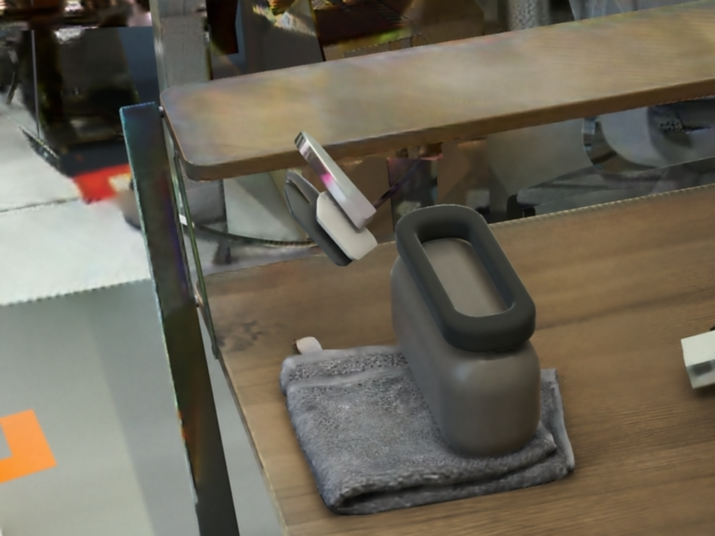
Query: Tell me the distance from the camera to the grey towel at x=363, y=428. [feet] A rough figure will do.
Result: 5 ft
Query: As seen in the photo, which lies farther from the camera: pixel x=664, y=100 or pixel x=117, y=185?
Result: Pixel x=117, y=185
Query: Pixel x=142, y=317 and the grey towel at x=363, y=428: distance? [feet] A rough figure will do.
Result: 5 ft
Query: Could you estimate how far pixel x=142, y=317 is from the camera? [feet] A rough figure will do.
Result: 10 ft
Query: Need the farther of pixel x=348, y=235 and pixel x=636, y=15 from the camera.
Result: Pixel x=636, y=15
Query: Could you estimate how far pixel x=706, y=312 is from the camera? [feet] A rough figure will do.
Result: 5 ft
Query: How far do you reckon pixel x=348, y=235 is from pixel x=117, y=185? [feet] A rough figure will do.
Result: 6 ft
Query: Looking at this photo, what's the depth of pixel x=702, y=394? [feet] A rough figure will do.
Result: 5 ft
